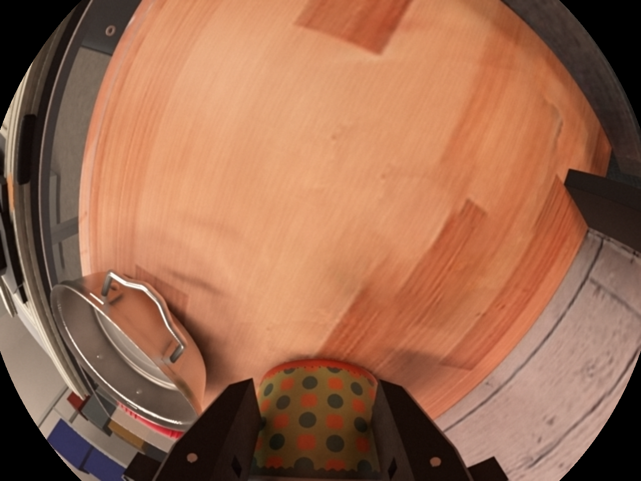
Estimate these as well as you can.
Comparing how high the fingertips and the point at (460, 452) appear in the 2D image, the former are higher.
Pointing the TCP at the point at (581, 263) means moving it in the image up.
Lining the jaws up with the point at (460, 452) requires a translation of 9 centimetres to the right and 8 centimetres down.
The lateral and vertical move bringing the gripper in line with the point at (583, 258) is 15 centimetres to the right and 5 centimetres up.
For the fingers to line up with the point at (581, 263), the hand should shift 15 centimetres to the right.
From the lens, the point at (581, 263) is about 7 centimetres away.
